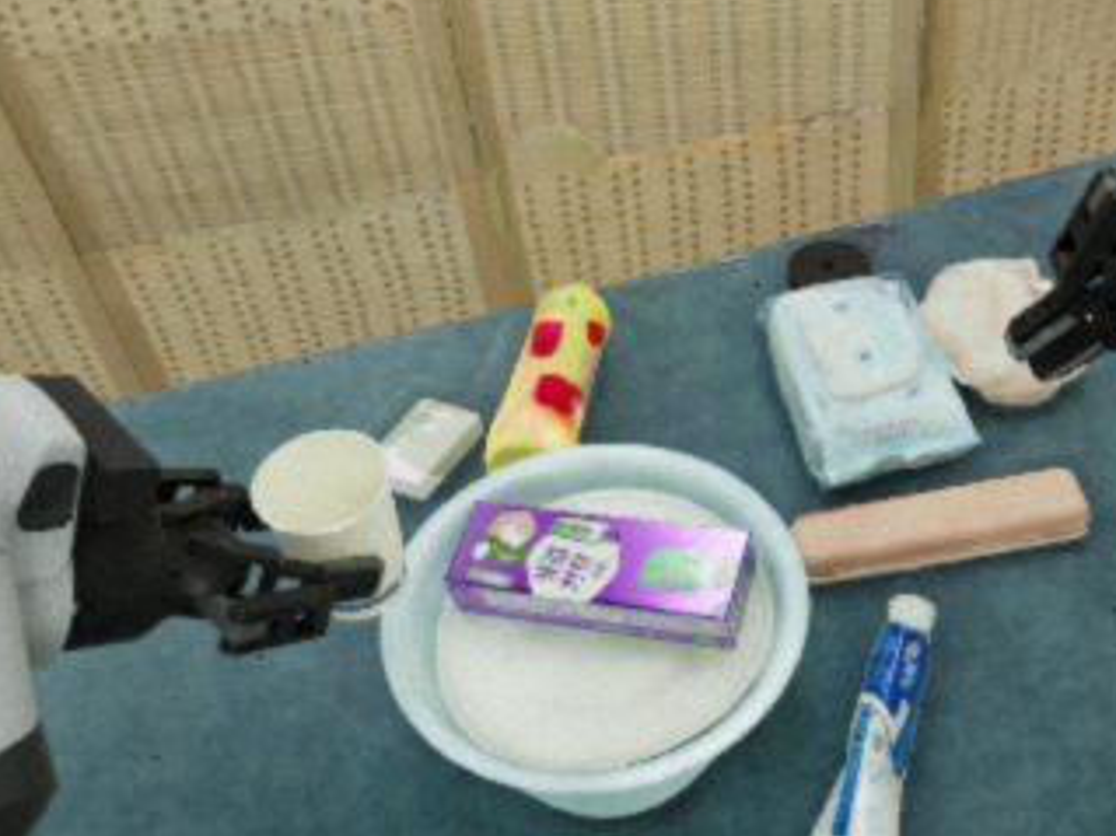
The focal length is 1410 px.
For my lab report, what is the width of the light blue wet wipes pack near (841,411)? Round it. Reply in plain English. Measured across, the light blue wet wipes pack near (841,411) comes to 12 cm.
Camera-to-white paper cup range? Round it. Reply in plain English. The white paper cup appears at a camera distance of 78 cm.
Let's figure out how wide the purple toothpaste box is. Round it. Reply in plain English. The real width of the purple toothpaste box is roughly 7 cm.
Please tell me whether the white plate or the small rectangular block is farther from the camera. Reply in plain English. For the white plate versus the small rectangular block, the deeper object is the small rectangular block.
